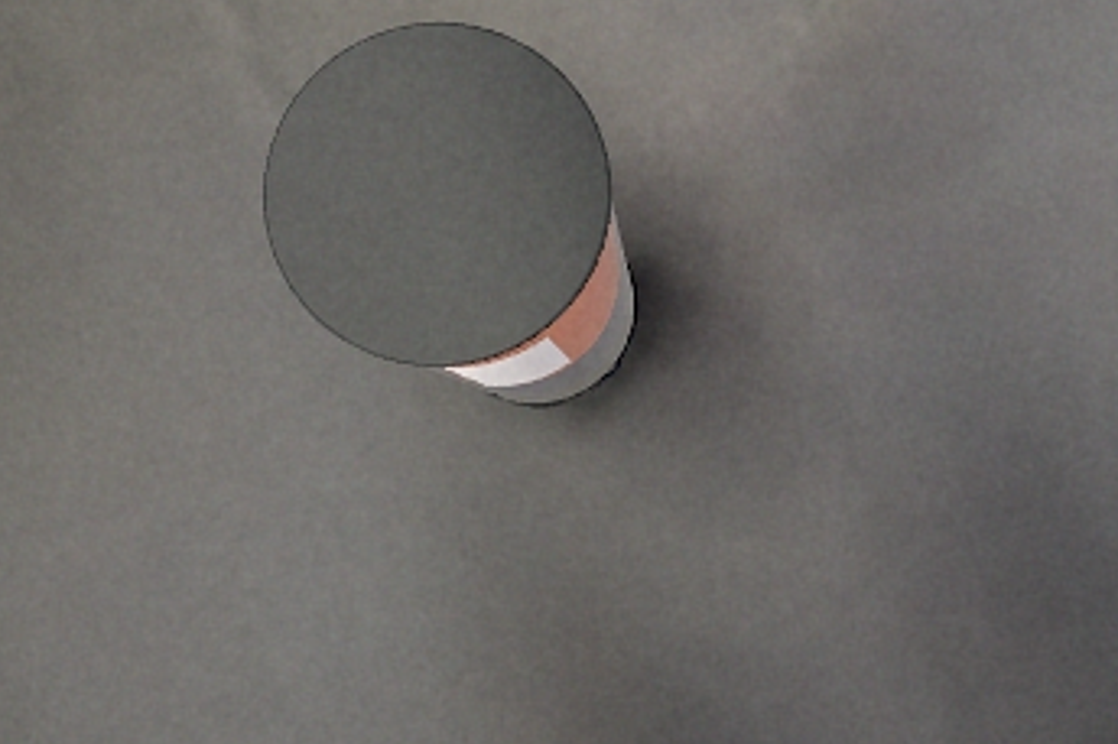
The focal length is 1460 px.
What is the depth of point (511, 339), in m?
0.17
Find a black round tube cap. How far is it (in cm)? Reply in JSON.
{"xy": [368, 199], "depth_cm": 17.4}
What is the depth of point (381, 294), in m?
0.17
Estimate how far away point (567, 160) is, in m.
0.17
